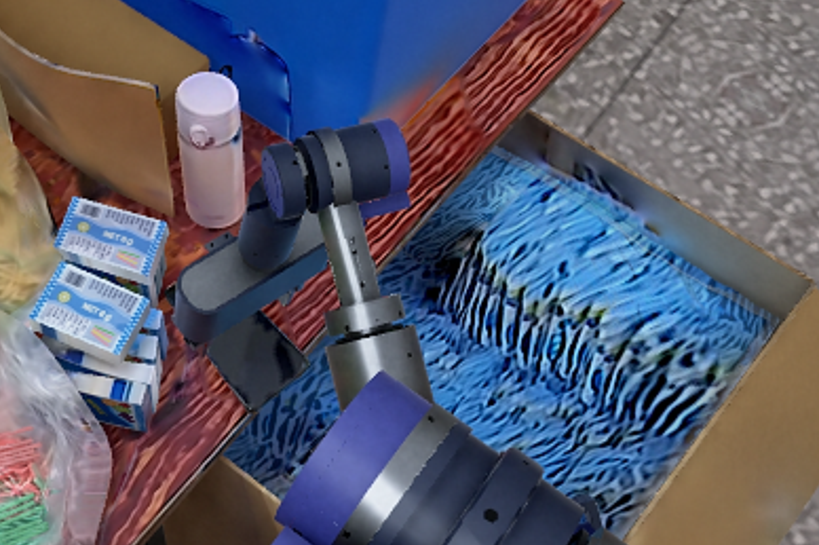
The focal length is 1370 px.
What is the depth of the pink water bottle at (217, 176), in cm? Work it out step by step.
True size ~ 6.3 cm
Endpoints: (184, 179), (244, 175)
Apparent size = sqrt((244 - 184)**2 + (179 - 175)**2) = 60 px
Distance from the camera = focal length * true size / apparent size = 1370 * 6.3 / 60 = 143.8 cm
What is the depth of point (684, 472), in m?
1.43
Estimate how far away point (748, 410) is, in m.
1.48
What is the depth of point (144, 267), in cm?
133.4
